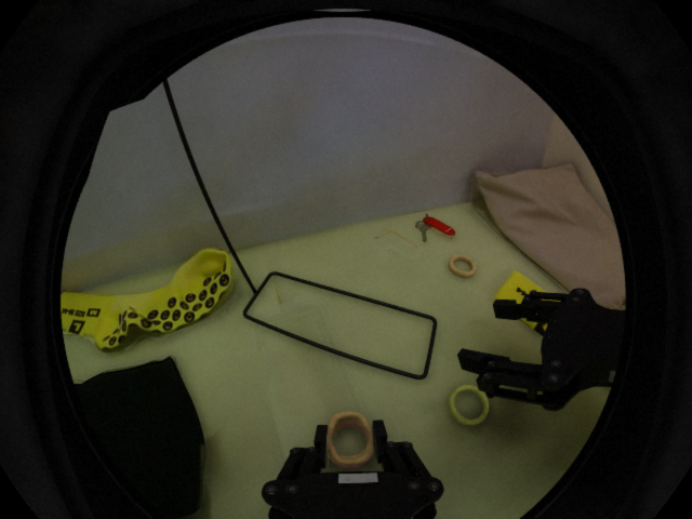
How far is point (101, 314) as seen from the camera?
10.39 inches

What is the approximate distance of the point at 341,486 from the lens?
10.6 cm

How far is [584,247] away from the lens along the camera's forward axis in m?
0.318

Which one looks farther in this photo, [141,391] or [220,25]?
[141,391]

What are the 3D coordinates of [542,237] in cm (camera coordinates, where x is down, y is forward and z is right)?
(-3.3, 34.5, 29.6)

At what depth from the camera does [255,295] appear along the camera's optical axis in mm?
304

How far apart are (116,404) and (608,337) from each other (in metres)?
0.387

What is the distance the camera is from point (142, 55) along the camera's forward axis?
11 millimetres

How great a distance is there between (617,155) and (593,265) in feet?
1.468

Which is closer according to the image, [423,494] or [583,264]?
[423,494]

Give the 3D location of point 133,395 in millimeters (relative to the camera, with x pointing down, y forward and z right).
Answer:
(130, 188, -204)

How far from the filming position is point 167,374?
0.714 ft

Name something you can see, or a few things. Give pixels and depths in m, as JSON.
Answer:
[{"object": "red key tag", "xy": [447, 231], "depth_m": 0.389}, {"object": "yellow dotted sock", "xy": [209, 275], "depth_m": 0.315}, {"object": "yellow-green ring", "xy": [483, 401], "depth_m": 0.206}, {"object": "black wire rack", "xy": [223, 231], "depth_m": 0.250}, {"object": "beige ring", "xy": [358, 460], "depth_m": 0.153}]

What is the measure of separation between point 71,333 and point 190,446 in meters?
0.262

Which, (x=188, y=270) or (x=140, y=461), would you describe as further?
(x=188, y=270)

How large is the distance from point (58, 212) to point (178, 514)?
0.875 feet

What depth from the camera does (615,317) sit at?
0.358 feet

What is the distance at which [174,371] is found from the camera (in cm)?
22.3
